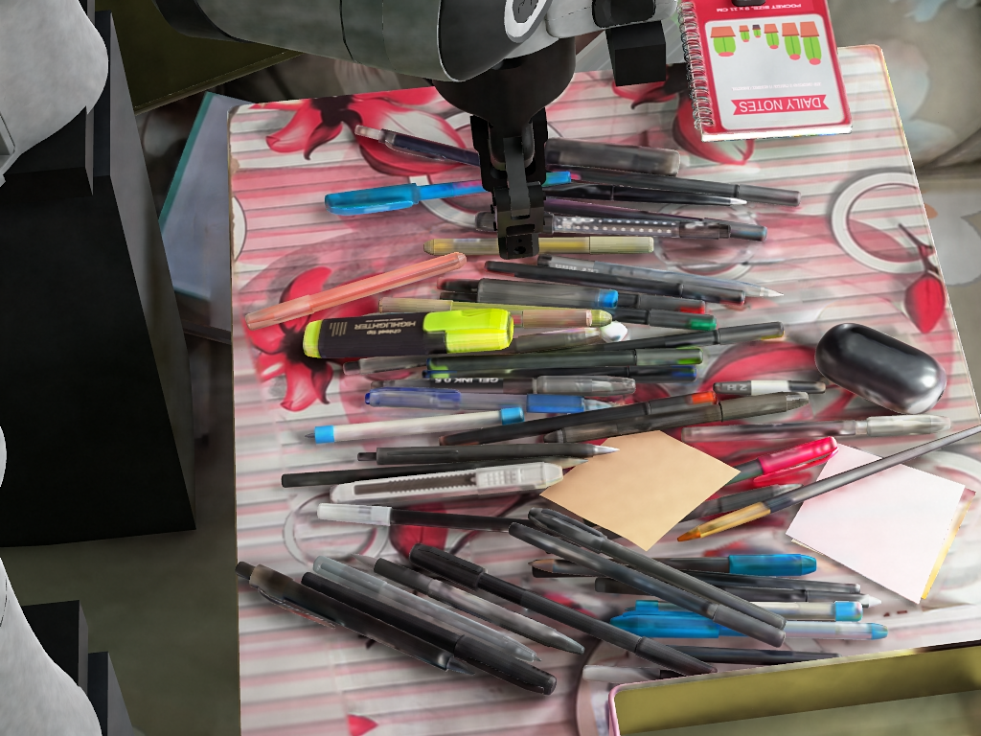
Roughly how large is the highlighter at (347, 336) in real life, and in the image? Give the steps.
Physical size ≈ 7.3 cm
Edges: (303, 338), (425, 333)
Apparent size = √((425 − 303)² + (338 − 333)²) = 122 px
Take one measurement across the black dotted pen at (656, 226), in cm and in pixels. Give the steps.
Physical size ≈ 10.8 cm
Edges: (551, 224), (730, 229)
Apparent size = √((730 − 551)² + (229 − 224)²) = 179 px
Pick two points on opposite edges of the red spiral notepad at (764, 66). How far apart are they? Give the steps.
Physical size ≈ 9.6 cm
Edges: (688, 71), (840, 62)
Apparent size = √((840 − 688)² + (71 − 62)²) = 152 px
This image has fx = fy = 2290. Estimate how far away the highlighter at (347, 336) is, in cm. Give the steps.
Distance from the camera = focal length × physical size / apparent size = 2290 × 7.3 / 122 = 137.0 cm
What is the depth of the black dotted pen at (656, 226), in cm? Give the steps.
Distance from the camera = focal length × physical size / apparent size = 2290 × 10.8 / 179 = 138.2 cm
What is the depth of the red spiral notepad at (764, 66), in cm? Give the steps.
Distance from the camera = focal length × physical size / apparent size = 2290 × 9.6 / 152 = 144.6 cm
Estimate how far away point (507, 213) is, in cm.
116.5
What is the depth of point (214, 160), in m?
1.694
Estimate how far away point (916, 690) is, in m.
1.179
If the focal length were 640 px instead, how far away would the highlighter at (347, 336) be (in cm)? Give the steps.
Distance from the camera = focal length × physical size / apparent size = 640 × 7.3 / 122 = 38.3 cm
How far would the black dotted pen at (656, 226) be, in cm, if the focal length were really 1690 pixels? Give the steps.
Distance from the camera = focal length × physical size / apparent size = 1690 × 10.8 / 179 = 102.0 cm
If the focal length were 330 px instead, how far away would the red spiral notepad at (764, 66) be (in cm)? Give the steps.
Distance from the camera = focal length × physical size / apparent size = 330 × 9.6 / 152 = 20.8 cm
